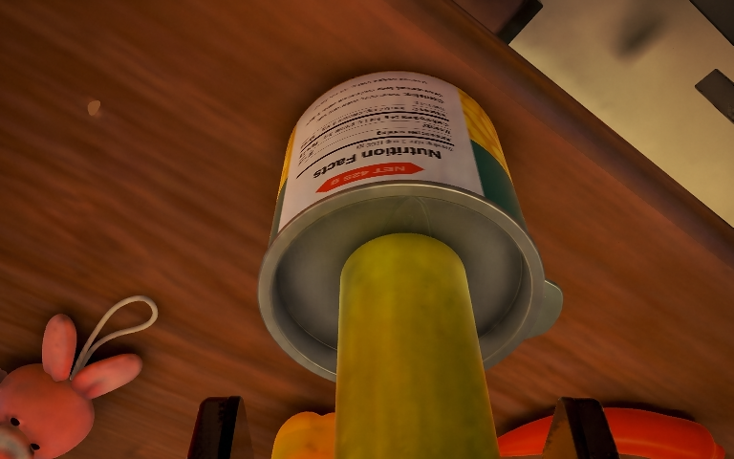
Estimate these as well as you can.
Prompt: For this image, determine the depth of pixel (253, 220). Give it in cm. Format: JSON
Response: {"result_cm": 20.5}

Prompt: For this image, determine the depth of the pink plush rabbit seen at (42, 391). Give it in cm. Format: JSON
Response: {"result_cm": 23.0}

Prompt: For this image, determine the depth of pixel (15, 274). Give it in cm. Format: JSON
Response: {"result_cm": 21.9}

